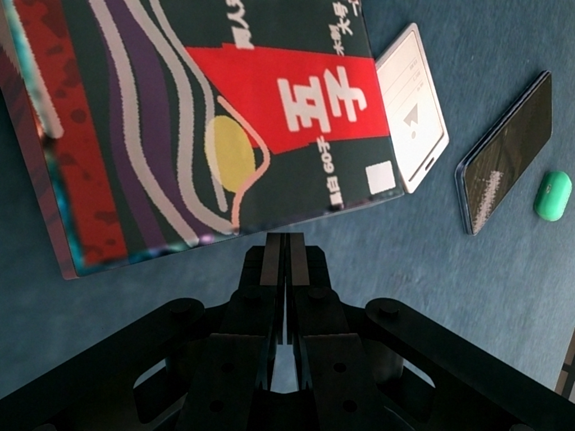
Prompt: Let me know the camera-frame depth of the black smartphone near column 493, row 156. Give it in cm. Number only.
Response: 33.5

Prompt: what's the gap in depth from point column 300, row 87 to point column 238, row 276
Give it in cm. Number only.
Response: 4.6

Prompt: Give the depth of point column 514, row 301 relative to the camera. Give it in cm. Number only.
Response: 48.4

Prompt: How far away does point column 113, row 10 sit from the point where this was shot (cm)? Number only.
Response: 11.2

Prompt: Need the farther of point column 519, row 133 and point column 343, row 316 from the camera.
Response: point column 519, row 133

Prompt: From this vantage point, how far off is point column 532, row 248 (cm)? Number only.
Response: 48.5

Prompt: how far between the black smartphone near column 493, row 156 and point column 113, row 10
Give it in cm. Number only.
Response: 31.4

